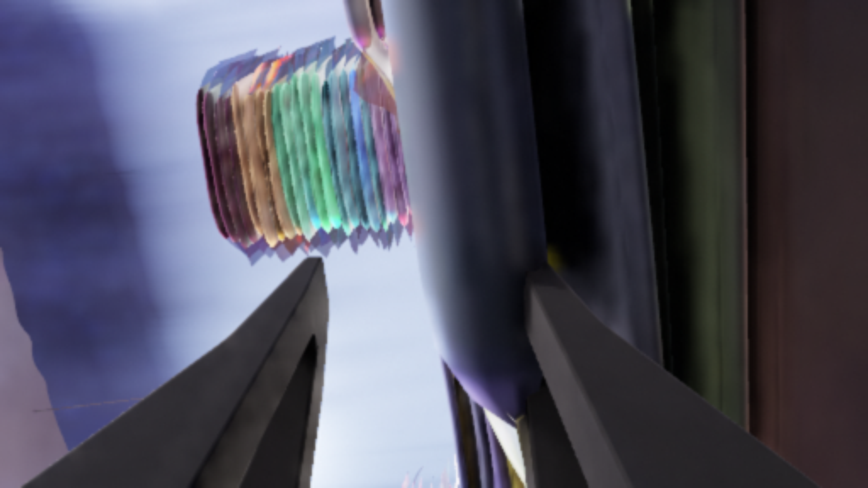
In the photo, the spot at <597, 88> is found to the right of the gripper.
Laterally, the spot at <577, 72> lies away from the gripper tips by 2.7 centimetres right.
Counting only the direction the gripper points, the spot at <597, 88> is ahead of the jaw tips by 0.6 centimetres.
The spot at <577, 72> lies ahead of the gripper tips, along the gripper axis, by 1.2 centimetres.
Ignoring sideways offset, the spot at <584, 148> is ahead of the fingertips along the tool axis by 0.6 centimetres.
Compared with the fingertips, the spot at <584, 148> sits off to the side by 2.9 centimetres right.
